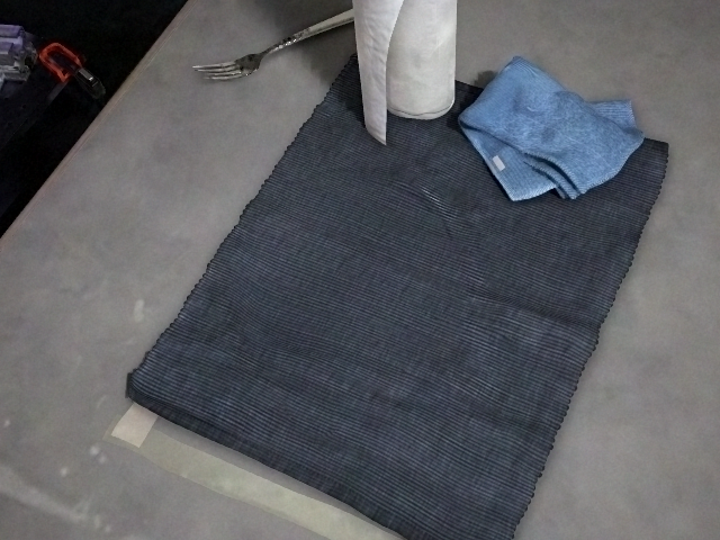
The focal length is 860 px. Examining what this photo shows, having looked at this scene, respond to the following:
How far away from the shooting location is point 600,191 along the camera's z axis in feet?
2.555

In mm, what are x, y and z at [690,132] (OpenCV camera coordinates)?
(306, -128, 809)

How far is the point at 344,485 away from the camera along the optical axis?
667 mm

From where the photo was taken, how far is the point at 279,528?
660 millimetres

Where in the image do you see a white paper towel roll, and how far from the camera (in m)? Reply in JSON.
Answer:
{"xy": [402, 57], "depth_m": 0.763}

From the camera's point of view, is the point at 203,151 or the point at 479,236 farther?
the point at 203,151

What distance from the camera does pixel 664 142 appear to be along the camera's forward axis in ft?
2.613

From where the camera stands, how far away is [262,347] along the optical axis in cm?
72.7

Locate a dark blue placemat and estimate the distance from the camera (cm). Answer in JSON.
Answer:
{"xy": [335, 276], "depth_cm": 76.1}

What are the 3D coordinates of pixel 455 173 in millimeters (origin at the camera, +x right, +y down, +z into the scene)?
(88, -89, 798)

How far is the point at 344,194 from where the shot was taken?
0.801 m

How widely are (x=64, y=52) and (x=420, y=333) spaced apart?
0.514 meters

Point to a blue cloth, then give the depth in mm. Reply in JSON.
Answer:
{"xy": [523, 152], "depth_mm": 783}

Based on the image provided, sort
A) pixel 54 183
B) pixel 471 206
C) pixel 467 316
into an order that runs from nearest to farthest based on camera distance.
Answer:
pixel 467 316 < pixel 471 206 < pixel 54 183

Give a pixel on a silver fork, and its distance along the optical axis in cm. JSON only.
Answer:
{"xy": [251, 62], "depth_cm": 89.3}

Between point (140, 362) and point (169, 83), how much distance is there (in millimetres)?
314

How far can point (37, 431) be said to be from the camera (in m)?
0.714

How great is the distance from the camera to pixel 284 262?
30.38 inches

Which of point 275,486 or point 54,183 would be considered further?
point 54,183

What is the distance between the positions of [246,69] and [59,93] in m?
0.216

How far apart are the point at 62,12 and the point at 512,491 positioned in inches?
29.03
